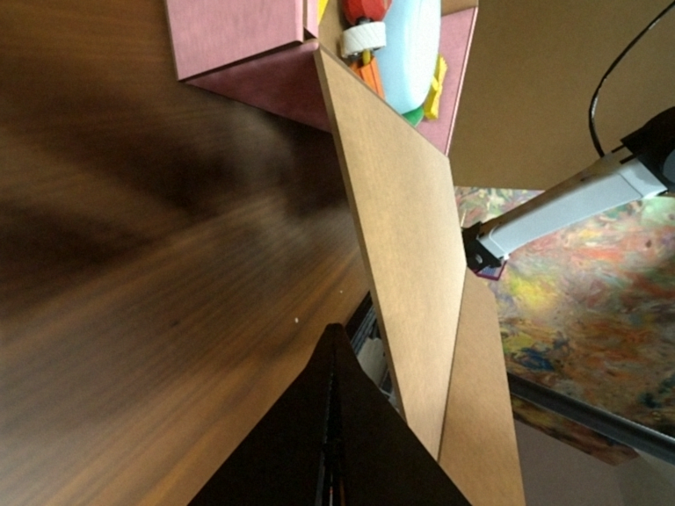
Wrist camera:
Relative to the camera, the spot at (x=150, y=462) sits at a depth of 11.9 cm.
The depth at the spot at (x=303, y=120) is 14.6 cm.
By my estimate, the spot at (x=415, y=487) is 3.1 cm from the camera.
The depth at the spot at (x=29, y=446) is 7.9 cm.
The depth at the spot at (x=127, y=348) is 9.8 cm.
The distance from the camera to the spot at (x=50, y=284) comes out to 7.5 cm.
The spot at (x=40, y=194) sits 6.9 cm from the camera.
